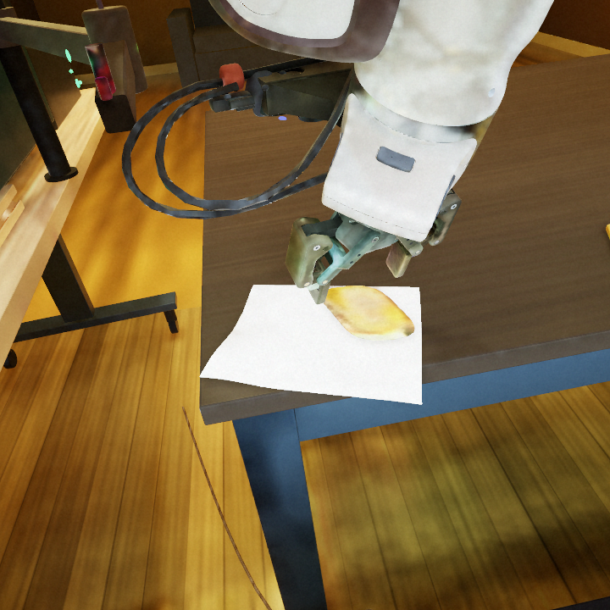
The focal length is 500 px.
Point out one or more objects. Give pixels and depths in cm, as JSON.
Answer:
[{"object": "napkin", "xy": [312, 352], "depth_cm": 46.1}]

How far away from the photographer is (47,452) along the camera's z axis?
1.359m

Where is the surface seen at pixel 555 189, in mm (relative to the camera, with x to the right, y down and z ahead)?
(346, -160, 687)

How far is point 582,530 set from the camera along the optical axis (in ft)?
3.414

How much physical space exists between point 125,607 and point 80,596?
105 millimetres

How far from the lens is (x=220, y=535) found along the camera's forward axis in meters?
1.115

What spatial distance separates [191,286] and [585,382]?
5.326ft

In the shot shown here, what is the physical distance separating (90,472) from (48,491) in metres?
0.102

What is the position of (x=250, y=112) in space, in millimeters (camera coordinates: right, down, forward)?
(-127, -447, 1161)

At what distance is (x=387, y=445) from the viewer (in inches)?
49.80

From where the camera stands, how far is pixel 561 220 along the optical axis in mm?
616

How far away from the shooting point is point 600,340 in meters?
0.453

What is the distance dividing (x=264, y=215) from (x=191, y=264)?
4.762ft

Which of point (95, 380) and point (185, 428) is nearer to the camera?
point (185, 428)

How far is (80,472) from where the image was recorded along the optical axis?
1295mm

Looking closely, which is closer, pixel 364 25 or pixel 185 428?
pixel 364 25

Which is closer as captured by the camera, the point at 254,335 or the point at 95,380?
the point at 254,335

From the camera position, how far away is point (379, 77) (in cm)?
26.4
